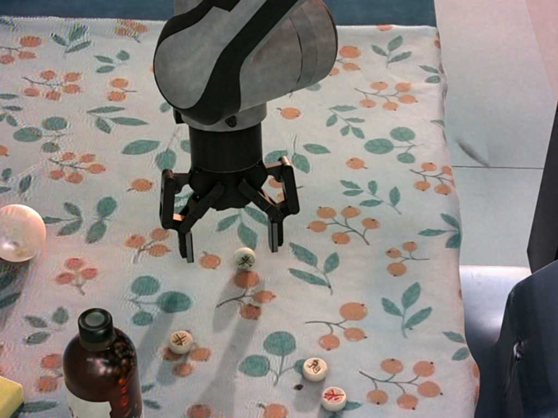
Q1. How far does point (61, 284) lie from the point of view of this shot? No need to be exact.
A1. 1.3 m

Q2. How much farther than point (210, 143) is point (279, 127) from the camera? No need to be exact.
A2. 0.3 m

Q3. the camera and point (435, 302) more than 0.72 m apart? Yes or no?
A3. Yes

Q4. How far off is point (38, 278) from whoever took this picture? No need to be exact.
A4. 1.3 m

